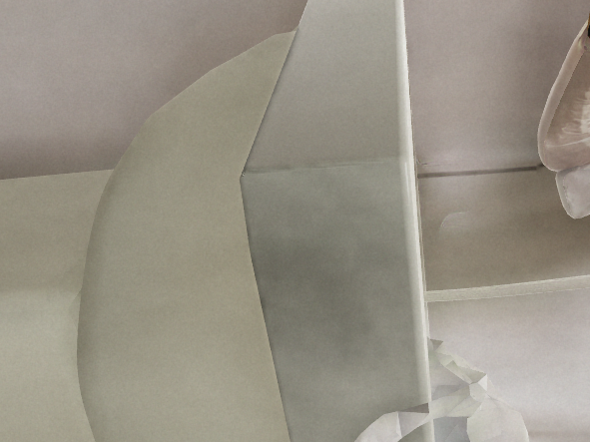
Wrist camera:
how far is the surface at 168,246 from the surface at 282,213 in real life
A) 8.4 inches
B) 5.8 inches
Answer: A) 8.4 inches
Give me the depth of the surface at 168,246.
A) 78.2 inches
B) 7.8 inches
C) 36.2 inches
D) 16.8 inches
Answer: D) 16.8 inches
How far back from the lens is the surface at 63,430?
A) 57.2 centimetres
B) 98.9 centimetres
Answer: A) 57.2 centimetres
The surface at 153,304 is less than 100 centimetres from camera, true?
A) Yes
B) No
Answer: A) Yes
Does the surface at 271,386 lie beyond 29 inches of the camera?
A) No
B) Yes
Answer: A) No
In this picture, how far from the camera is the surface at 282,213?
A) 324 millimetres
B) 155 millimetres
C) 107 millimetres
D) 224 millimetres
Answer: D) 224 millimetres
